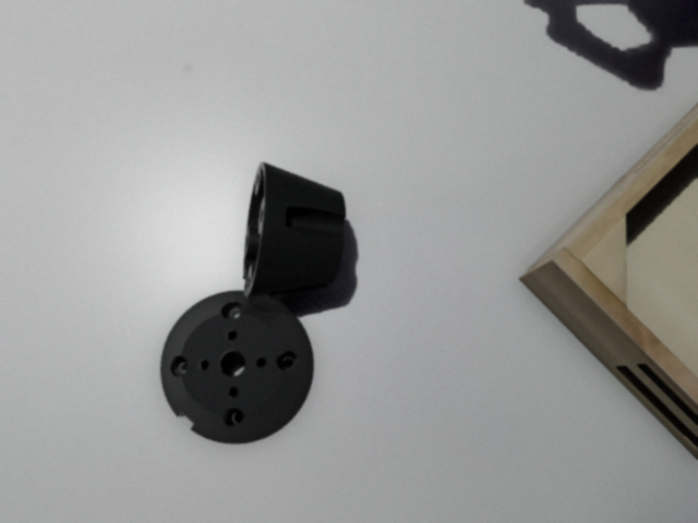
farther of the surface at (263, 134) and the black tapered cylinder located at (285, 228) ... the surface at (263, 134)
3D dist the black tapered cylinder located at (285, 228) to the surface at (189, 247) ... 0.076 metres
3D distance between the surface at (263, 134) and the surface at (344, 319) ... 0.105 metres
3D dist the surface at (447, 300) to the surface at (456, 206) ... 0.049 metres
